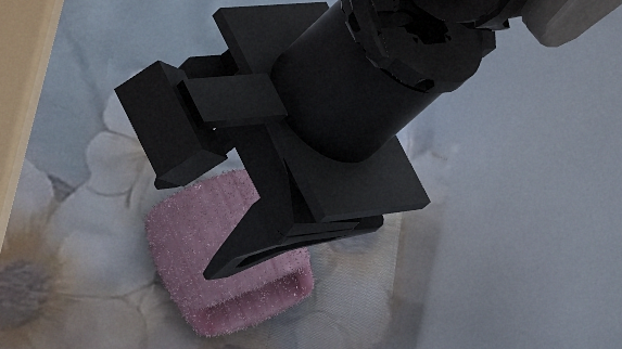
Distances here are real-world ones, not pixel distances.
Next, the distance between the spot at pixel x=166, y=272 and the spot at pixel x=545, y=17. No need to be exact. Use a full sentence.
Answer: Between the spot at pixel x=166, y=272 and the spot at pixel x=545, y=17, the distance is 0.3 meters.
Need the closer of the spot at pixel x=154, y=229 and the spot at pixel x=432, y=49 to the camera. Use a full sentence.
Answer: Looking at the spot at pixel x=154, y=229 and the spot at pixel x=432, y=49, what sits nearer the lens is the spot at pixel x=432, y=49.
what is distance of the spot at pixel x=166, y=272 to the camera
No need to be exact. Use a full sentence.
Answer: The scene depth at the spot at pixel x=166, y=272 is 1.4 meters.
